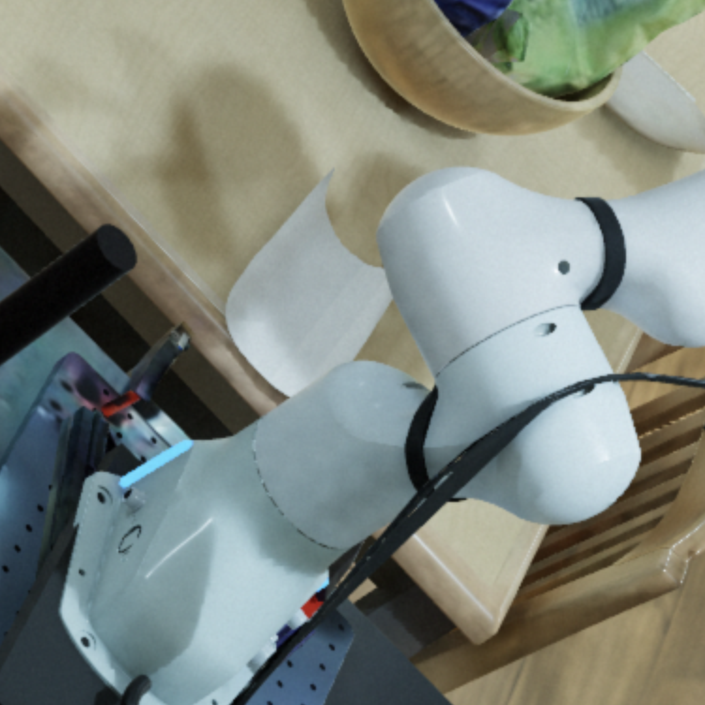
**Depth-wise, the spot at (568, 23) or the spot at (625, 309): which comes first? Use a full sentence.**
When the spot at (568, 23) and the spot at (625, 309) are compared by distance to the camera, the closer is the spot at (625, 309).

**What's the length of the vector from the white serviette at pixel (301, 277) to the spot at (568, 23)? Use a full sentence.**
The white serviette at pixel (301, 277) and the spot at (568, 23) sit about 1.3 ft from each other.

**Please tell me whether the spot at (435, 416) or the white serviette at pixel (301, 277) is farther from the camera. Use a full sentence.**
Out of the spot at (435, 416) and the white serviette at pixel (301, 277), the one further from the camera is the white serviette at pixel (301, 277).

**In the actual world, the spot at (309, 689) is how far from the spot at (57, 15)? Use a full sentence.**
The direct distance between the spot at (309, 689) and the spot at (57, 15) works out to 2.0 ft.

**What is the distance between the spot at (220, 153) and the spot at (435, 416), measured point to point? Use a full sentence.**
The Euclidean distance from the spot at (220, 153) to the spot at (435, 416) measures 2.3 ft.

**the depth at the spot at (220, 153)? Use a full sentence.**
The range from the camera to the spot at (220, 153) is 13.5 ft.

**What depth does the camera see the spot at (57, 15) at? Use a full sentence.**
The spot at (57, 15) sits 13.2 ft from the camera.

**Say the depth of the spot at (309, 689). Use a full sentence.**
The scene depth at the spot at (309, 689) is 12.4 ft.

